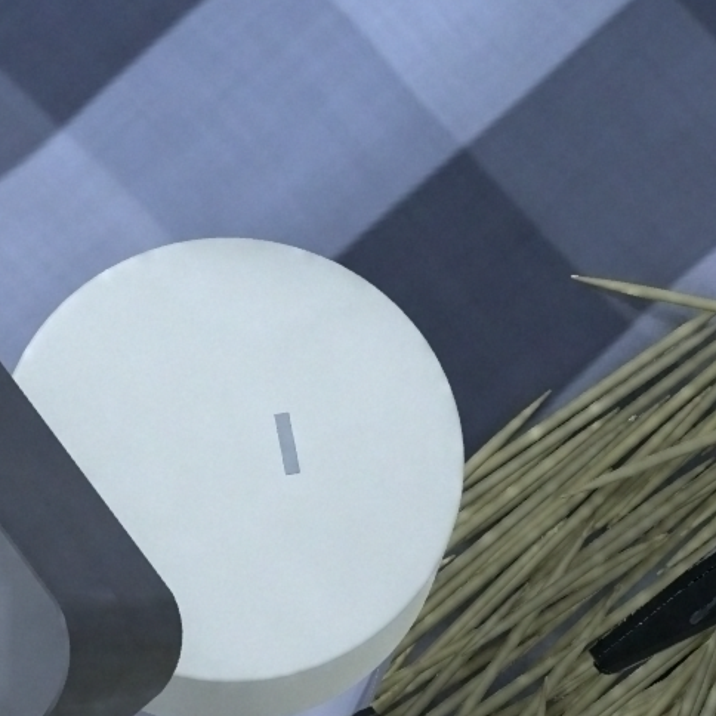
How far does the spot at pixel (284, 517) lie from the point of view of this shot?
31.2 cm
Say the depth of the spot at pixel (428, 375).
31.9 cm
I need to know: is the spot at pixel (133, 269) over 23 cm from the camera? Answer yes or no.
yes
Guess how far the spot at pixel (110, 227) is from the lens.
41.1 cm
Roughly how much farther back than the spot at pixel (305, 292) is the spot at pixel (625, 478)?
10.8 cm
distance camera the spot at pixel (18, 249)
40.9 cm
